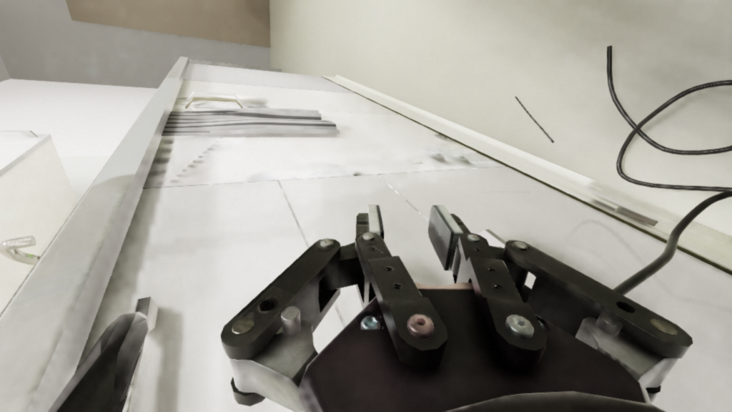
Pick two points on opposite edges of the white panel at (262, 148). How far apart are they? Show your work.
Physical size ≈ 75.5 cm
Endpoints: (155, 155), (446, 137)
Size in the image = √((446 − 155)² + (155 − 137)²) = 292 px
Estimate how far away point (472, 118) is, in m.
0.951
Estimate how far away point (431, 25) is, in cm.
108.1
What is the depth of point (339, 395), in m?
0.062
